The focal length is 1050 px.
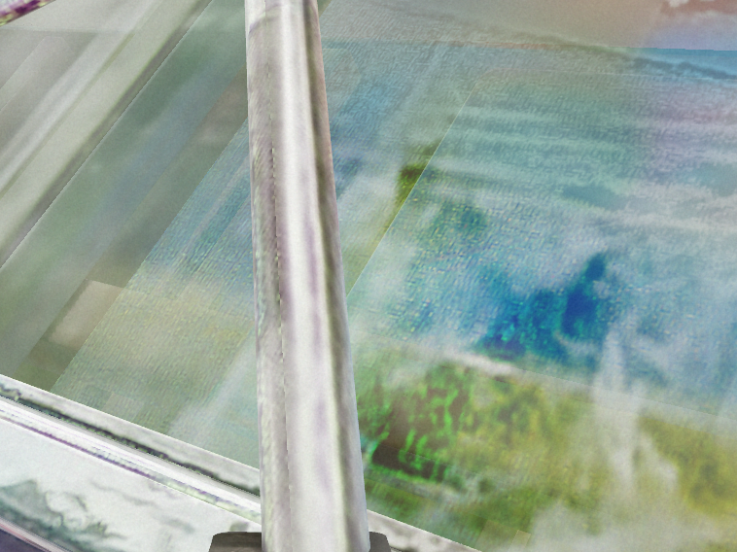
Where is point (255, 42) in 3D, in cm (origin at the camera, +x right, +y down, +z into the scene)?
(-2.2, -4.5, 20.3)

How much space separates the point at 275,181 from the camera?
6.96 inches

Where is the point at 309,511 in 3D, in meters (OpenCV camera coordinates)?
(-0.008, 0.031, 0.138)

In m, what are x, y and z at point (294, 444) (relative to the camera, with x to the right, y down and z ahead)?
(-0.010, 0.023, 0.144)

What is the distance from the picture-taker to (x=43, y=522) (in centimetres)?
27.0

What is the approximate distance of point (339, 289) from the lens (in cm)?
16.6

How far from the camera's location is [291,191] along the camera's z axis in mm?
175

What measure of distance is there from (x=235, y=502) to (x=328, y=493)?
13.4 cm

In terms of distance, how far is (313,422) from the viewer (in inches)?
5.76

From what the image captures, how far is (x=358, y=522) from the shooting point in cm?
14.0

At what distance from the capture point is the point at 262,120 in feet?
0.616

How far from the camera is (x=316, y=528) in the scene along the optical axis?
13.6 centimetres

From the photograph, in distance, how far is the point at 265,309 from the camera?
0.162 m
